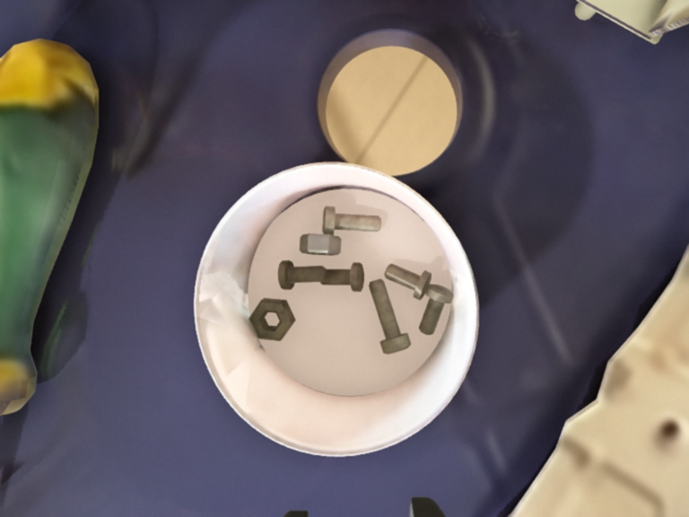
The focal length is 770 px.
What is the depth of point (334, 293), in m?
0.211
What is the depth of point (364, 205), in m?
0.209
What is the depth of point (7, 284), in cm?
20.1
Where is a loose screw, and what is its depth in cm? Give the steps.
Pixel: (431, 318)
Endpoints: (426, 334), (442, 286)
Apparent span = sqrt((442 - 426)^2 + (334 - 286)^2) = 51 px
Physical span ≈ 1.4 cm
Distance from the camera = focal length * physical span / apparent span = 770 * 1.4 / 51 = 21.1 cm
